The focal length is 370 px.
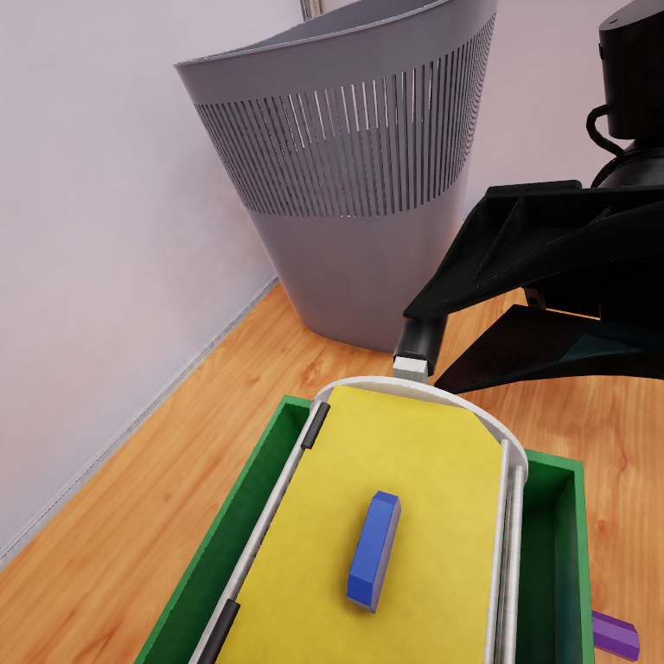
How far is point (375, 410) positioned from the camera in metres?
0.174

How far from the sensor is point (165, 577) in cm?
31.2

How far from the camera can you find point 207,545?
0.184 metres

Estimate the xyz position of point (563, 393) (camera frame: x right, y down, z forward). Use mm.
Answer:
(225, 60, 364)

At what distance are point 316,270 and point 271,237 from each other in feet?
0.184

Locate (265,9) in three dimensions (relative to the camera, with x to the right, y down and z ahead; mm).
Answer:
(-88, -427, 497)

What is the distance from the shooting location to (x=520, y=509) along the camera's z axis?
16.9 centimetres

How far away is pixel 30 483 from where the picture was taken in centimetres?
37.5

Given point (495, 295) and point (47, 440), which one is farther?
point (47, 440)

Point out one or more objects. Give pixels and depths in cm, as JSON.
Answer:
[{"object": "grey trash bin", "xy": [368, 290], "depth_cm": 37.5}]

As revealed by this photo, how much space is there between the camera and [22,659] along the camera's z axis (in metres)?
0.289

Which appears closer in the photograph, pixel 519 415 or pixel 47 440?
pixel 519 415

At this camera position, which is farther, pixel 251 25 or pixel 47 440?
pixel 251 25

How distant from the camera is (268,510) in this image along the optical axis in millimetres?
171

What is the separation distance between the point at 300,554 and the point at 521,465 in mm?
114

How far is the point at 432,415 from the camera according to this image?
0.166 m

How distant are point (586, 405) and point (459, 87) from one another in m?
0.297

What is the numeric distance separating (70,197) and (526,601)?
461mm
